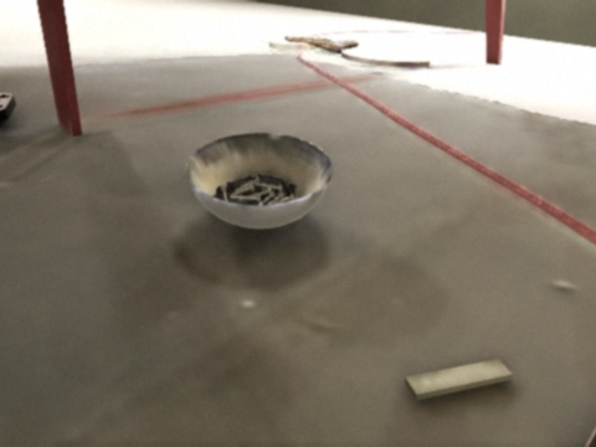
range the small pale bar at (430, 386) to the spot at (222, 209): 14.2cm
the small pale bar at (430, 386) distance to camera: 15.8cm
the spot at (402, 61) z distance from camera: 86.8cm
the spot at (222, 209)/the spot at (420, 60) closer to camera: the spot at (222, 209)
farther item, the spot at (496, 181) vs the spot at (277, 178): the spot at (496, 181)
